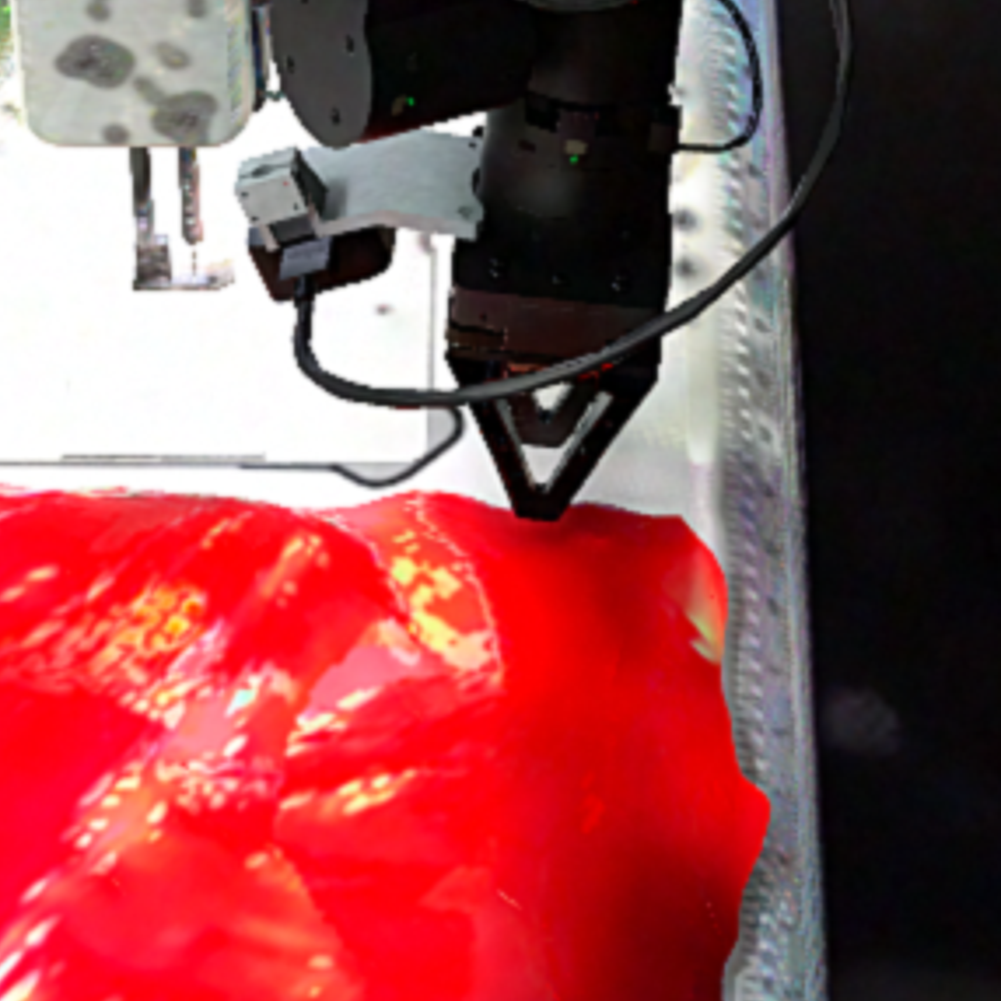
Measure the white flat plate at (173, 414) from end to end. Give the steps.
Physical size: about 6.8 cm
Edge pixels: (67, 404), (269, 404)
Size in pixels = 269 - 67 = 202 px
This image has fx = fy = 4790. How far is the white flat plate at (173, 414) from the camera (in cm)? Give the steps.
Depth = focal length * physical size / size in pixels = 4790 * 6.8 / 202 = 161.2 cm
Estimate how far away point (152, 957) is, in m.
1.417
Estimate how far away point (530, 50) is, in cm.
141.8
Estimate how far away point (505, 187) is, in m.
1.475
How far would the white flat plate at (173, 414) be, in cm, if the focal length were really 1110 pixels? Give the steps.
Depth = focal length * physical size / size in pixels = 1110 * 6.8 / 202 = 37.4 cm
